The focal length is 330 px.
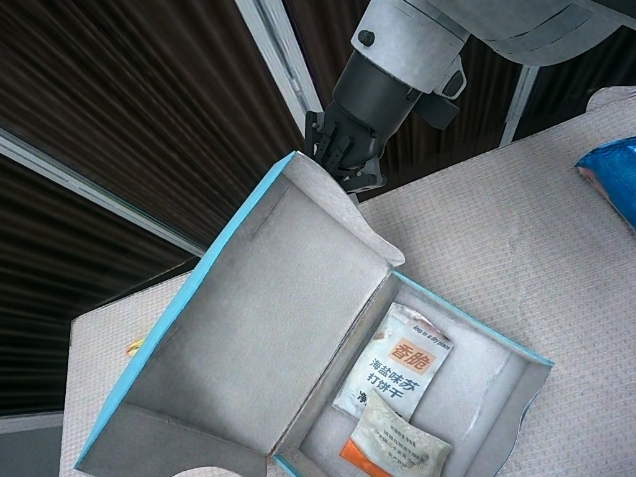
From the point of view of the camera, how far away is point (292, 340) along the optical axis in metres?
0.388

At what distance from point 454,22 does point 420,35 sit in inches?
1.03

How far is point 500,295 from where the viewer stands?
48.1 centimetres

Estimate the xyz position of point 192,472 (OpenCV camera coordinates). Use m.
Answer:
(-0.193, 0.362, 0.517)

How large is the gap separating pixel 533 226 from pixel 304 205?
362 mm

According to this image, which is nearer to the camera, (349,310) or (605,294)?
(349,310)

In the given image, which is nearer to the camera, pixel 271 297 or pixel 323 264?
pixel 271 297

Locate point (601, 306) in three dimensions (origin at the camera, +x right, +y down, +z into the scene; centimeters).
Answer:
(37.4, 9.0, 44.1)

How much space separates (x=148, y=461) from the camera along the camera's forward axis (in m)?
0.284

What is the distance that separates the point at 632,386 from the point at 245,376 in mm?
461

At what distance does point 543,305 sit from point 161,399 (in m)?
0.492

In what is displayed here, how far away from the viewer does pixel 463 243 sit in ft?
1.714

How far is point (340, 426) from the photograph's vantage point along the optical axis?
0.473 meters

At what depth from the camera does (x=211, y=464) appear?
33.0 centimetres

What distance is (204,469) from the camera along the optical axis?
1.683 feet

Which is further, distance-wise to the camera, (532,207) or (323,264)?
(532,207)

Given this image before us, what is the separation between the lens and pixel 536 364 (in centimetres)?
39.1
